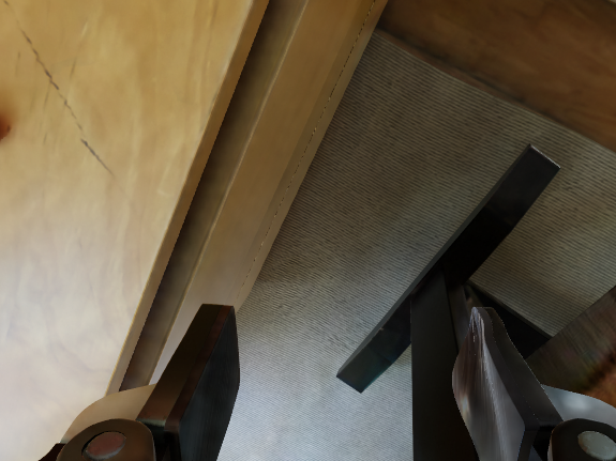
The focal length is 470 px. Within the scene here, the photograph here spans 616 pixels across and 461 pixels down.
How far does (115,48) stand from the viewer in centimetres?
22.1

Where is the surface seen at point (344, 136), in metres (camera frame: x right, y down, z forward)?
(0.076, -0.193, 0.968)

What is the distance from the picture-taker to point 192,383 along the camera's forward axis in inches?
3.15

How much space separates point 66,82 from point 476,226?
740mm

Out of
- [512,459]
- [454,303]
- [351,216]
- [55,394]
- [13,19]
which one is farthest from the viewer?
[351,216]

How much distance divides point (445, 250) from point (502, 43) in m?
0.403

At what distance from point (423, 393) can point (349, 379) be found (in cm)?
42.8

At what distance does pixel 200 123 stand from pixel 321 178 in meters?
0.786

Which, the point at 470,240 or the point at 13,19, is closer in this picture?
the point at 13,19

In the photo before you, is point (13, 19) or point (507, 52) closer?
point (13, 19)

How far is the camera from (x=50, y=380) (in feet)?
0.959

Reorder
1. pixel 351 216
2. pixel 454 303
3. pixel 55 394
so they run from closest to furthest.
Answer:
pixel 55 394 < pixel 454 303 < pixel 351 216

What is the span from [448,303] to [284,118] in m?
0.494

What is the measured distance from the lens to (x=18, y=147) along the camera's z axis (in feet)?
0.806

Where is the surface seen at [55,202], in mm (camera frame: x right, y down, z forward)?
(-129, -14, 252)

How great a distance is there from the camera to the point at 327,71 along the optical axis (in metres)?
0.425

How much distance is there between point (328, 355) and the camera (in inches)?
45.00

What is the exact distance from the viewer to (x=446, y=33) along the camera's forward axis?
2.875 feet

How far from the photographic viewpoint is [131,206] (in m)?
0.245

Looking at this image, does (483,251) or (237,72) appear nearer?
(237,72)

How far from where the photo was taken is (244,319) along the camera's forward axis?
115.1 cm

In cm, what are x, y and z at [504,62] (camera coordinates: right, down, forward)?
(37.1, -31.8, 87.3)
